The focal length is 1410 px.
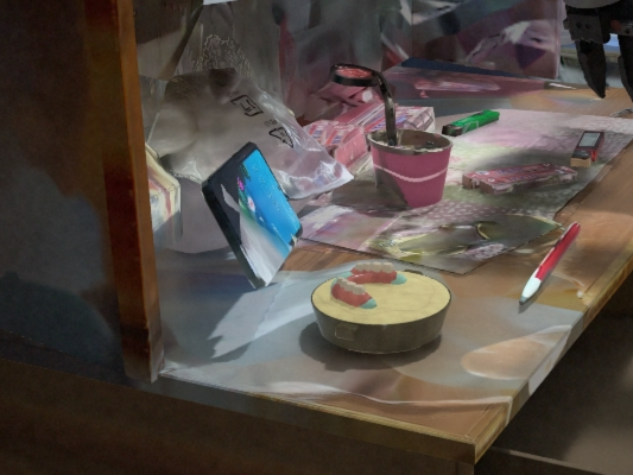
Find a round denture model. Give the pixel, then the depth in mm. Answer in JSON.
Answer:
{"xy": [366, 306], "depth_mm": 881}

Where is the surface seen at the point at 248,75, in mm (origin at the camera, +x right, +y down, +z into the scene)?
(-60, -144, 1256)

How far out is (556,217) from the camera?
1107 mm

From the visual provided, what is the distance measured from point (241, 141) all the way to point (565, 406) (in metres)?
0.308

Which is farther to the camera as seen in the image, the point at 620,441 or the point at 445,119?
the point at 445,119

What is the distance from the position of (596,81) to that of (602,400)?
1.297ft

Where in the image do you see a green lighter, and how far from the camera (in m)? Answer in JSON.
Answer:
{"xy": [456, 127], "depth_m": 1.322}

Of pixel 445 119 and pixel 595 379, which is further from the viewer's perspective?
pixel 445 119

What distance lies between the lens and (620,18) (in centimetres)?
124.5

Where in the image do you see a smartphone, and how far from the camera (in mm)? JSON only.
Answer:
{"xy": [267, 239], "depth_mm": 936}

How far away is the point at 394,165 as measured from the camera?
1.129 meters

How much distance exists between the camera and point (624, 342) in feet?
3.658

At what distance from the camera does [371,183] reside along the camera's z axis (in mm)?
1198

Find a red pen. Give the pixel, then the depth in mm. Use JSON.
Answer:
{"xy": [536, 284], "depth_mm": 960}

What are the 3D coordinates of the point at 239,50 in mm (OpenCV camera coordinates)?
(-68, -164, 1238)

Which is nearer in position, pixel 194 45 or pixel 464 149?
pixel 194 45

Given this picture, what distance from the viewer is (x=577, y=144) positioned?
1259mm

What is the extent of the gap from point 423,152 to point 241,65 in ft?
0.698

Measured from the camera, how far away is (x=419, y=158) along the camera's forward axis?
112.0cm

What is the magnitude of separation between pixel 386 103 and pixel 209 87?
0.502ft

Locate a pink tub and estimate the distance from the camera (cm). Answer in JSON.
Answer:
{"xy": [425, 181], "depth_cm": 112.9}

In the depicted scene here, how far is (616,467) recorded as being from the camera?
93.0 cm
